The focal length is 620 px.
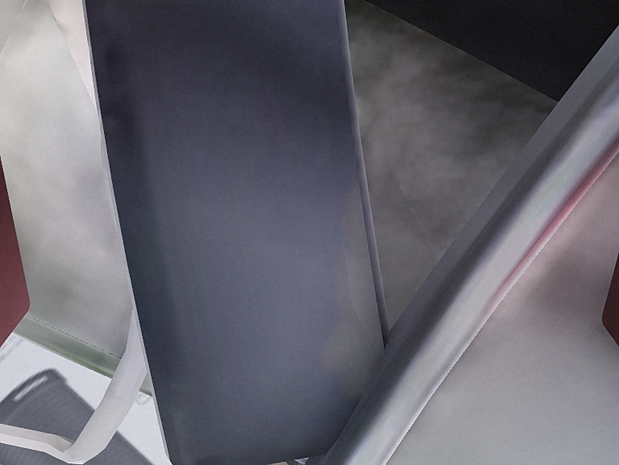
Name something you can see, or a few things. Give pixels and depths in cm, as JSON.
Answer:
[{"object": "white cord", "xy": [129, 384], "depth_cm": 17.6}]

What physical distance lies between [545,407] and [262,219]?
0.060 metres

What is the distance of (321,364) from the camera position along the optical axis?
12.4 centimetres

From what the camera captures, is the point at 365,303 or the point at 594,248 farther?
the point at 365,303

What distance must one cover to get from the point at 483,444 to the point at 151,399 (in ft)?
1.525

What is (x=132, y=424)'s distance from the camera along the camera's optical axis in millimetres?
530

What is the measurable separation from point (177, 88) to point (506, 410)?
82 millimetres

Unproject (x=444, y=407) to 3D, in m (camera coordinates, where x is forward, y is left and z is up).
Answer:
(0.105, -0.023, -0.029)

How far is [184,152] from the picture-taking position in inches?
4.66

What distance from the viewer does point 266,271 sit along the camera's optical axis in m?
0.122

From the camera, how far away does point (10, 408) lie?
0.522 m

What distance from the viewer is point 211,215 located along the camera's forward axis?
0.120 m

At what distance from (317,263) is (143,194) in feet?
0.118

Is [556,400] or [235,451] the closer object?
[556,400]

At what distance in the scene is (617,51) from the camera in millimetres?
112

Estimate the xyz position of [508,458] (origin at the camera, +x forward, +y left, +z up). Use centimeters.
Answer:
(10.7, -3.4, -3.9)

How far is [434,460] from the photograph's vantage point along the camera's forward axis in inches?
4.20
